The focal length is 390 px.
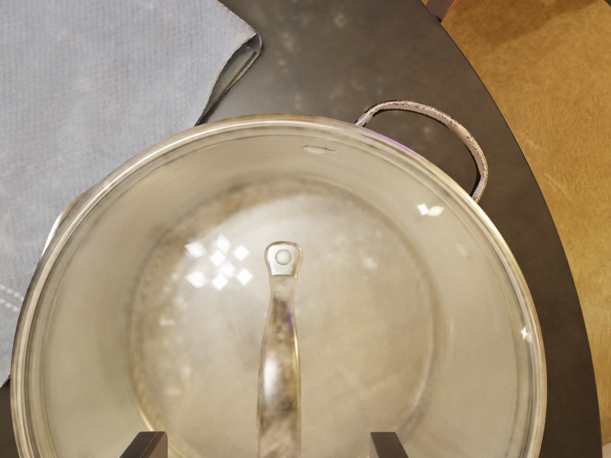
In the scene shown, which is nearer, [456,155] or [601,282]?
[456,155]

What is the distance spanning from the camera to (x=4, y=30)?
0.30 m

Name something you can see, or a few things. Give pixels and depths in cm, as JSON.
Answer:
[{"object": "silver pot", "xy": [416, 106], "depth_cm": 21.3}]

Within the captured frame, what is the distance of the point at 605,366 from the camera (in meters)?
1.05

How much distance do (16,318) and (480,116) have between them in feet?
1.26

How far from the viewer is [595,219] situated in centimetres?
108.1

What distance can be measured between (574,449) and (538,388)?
0.17m

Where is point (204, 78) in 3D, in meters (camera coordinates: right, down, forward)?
(-0.076, -0.112, 0.288)

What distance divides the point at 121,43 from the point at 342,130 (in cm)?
21.6

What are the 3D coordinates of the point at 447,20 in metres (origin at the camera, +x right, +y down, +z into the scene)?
(0.395, -0.582, 1.103)

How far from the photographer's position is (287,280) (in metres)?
0.16

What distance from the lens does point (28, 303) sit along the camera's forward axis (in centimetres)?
17.6

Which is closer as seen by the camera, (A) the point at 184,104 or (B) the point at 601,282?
(A) the point at 184,104

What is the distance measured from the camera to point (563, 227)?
3.530 ft

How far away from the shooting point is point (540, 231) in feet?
1.02

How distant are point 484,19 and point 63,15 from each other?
3.748ft

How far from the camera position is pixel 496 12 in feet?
3.64

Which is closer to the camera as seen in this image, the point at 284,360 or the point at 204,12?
the point at 284,360
